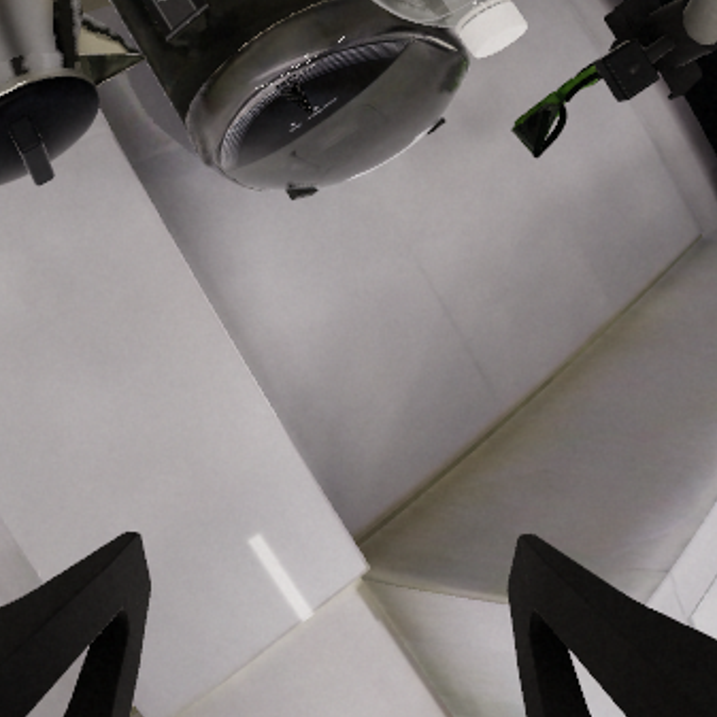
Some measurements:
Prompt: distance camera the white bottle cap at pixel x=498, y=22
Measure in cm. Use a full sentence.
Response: The white bottle cap at pixel x=498, y=22 sits 27.2 cm from the camera.

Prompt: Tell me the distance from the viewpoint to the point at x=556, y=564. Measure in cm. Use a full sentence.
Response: Looking through the camera, the point at x=556, y=564 is about 9.5 cm away.

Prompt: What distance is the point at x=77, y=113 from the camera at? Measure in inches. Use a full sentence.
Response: Along the camera's viewing axis, the point at x=77, y=113 is 12.0 in out.

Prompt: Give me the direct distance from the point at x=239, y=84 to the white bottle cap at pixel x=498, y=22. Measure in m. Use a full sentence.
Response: Between the point at x=239, y=84 and the white bottle cap at pixel x=498, y=22, the distance is 0.138 m.

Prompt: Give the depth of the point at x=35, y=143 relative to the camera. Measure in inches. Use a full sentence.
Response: Relative to the camera, the point at x=35, y=143 sits at a depth of 10.9 in.

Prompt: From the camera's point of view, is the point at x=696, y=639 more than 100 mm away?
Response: No.

